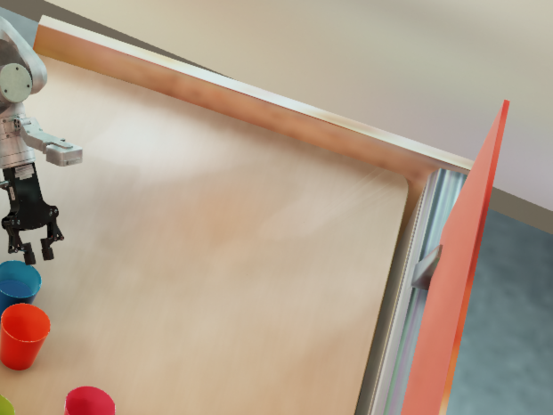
Q1. How about the red plastic cup at (24, 329), does it exceed 0.05 metres across? Answer yes or no.
A1. yes

Q2. Give me the longest visible dimension of the red plastic cup at (24, 329). In metres, please. No need to be exact. Leave out the unit.
A2. 0.1

